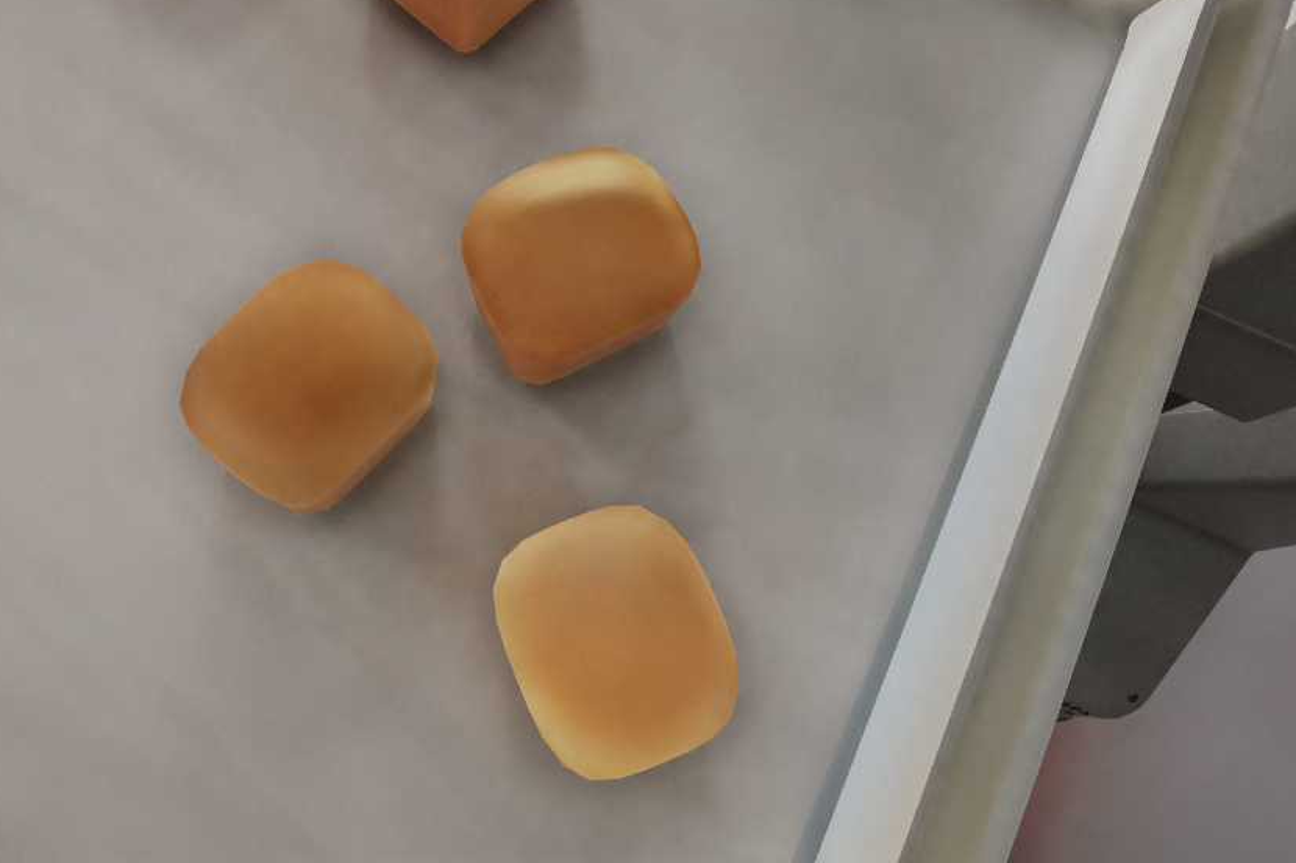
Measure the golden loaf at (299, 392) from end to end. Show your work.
Real size ≈ 5.5 cm
Edges: (224, 468), (396, 296)
Size in the image = sqrt((396 - 224)^2 + (468 - 296)^2) = 243 px
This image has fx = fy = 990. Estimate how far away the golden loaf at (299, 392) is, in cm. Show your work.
Distance = focal length * real size / size in the image = 990 * 5.5 / 243 = 22.4 cm
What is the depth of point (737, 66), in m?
0.310
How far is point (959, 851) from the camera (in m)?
0.215
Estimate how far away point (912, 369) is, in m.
0.288
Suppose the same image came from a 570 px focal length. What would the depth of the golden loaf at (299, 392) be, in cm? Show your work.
Distance = focal length * real size / size in the image = 570 * 5.5 / 243 = 12.9 cm
